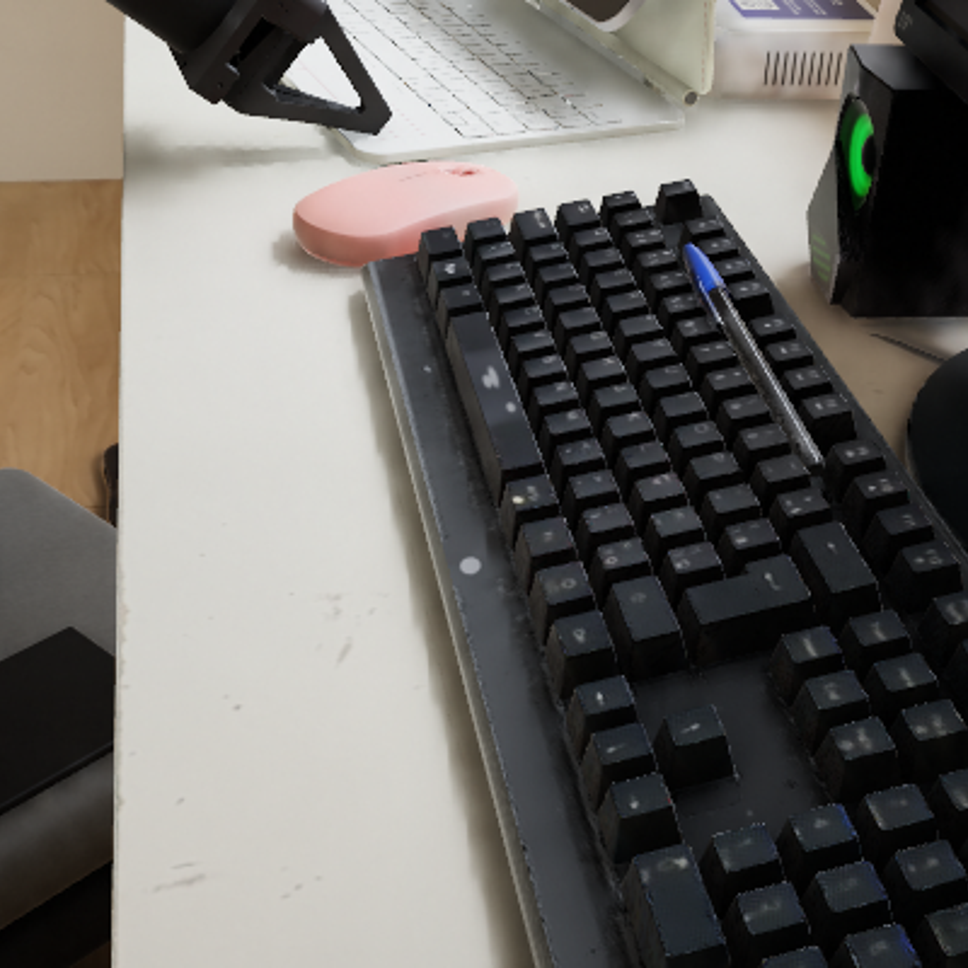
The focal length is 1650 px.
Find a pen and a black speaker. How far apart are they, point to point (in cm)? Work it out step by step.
Pen: pixel (707, 277), depth ≈ 60.5 cm
Black speaker: pixel (913, 168), depth ≈ 67.0 cm
Difference across the image ≈ 10.0 cm
Depth difference = 67.0 − 60.5 = 6.5 cm
Total distance = √(difference across the image² + depth difference²) = √(10.0² + 6.5²) = 11.9 cm
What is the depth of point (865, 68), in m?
0.672
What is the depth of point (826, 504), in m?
0.494
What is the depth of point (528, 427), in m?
0.544
